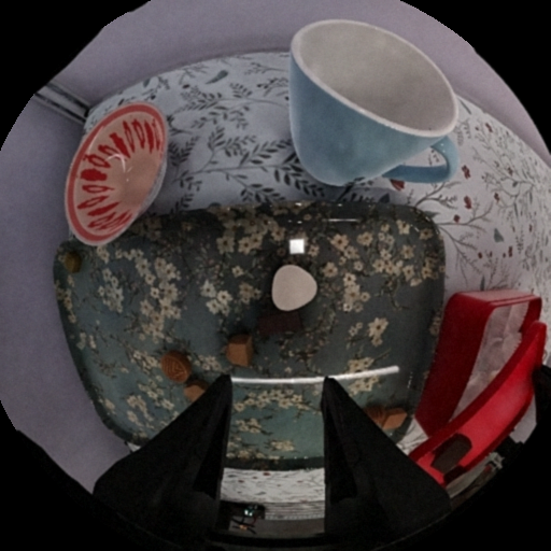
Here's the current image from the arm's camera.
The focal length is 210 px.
The depth of the white chocolate at 290,284 is 15.0cm.
Comparing the dark chocolate block at 285,319 and the point at 240,479, the more distant object is the point at 240,479.
The z-distance from the camera to the light brown square chocolate at 240,349 is 15.4cm.
distance from the light brown square chocolate at 240,349 to the white chocolate at 290,284 is roughly 6.3cm
